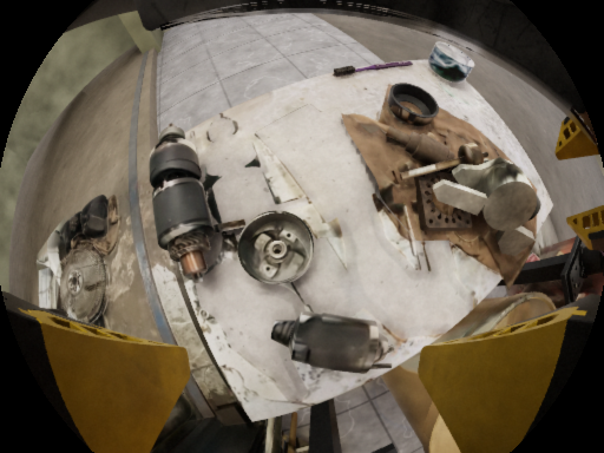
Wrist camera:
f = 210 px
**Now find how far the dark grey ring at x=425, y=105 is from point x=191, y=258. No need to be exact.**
15 inches

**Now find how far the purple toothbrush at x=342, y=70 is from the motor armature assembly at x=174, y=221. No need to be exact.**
13 inches

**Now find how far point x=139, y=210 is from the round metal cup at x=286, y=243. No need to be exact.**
31 inches

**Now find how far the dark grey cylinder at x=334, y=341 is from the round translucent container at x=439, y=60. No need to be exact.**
19 inches

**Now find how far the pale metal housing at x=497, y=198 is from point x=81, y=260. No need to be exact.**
48 inches

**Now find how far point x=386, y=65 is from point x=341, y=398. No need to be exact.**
36 inches

